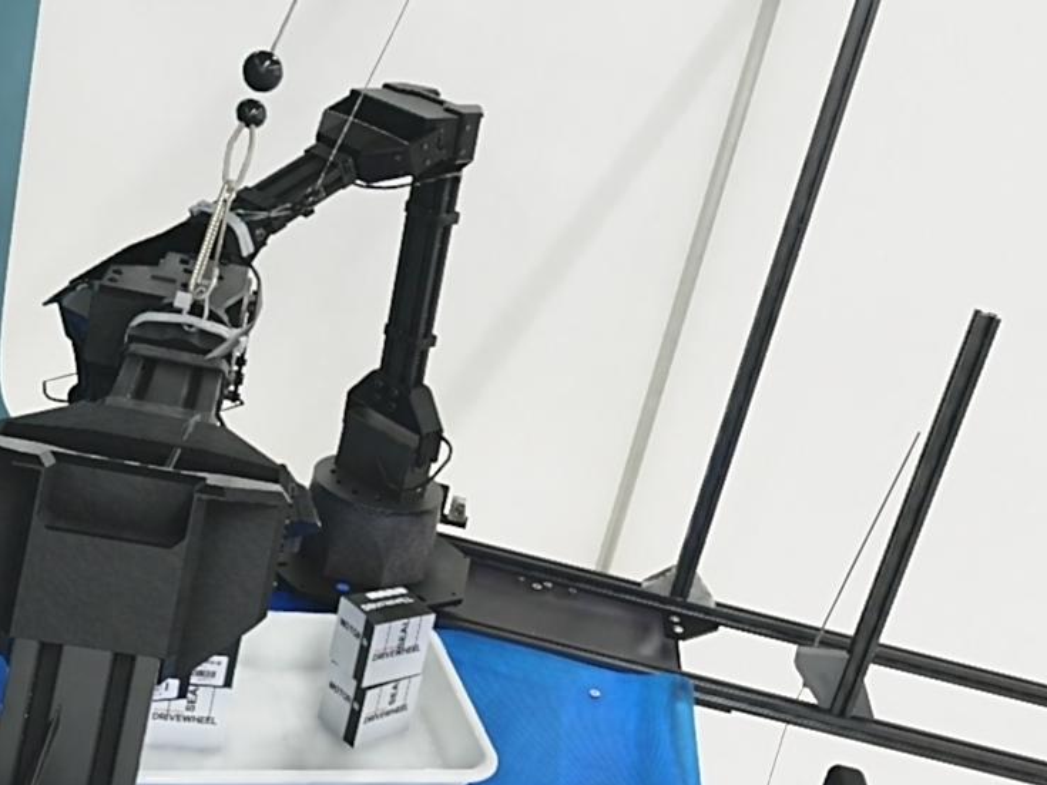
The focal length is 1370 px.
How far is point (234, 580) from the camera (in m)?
0.414
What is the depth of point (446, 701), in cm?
112.1
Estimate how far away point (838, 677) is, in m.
1.284
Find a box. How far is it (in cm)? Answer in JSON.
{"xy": [339, 708], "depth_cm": 108.1}
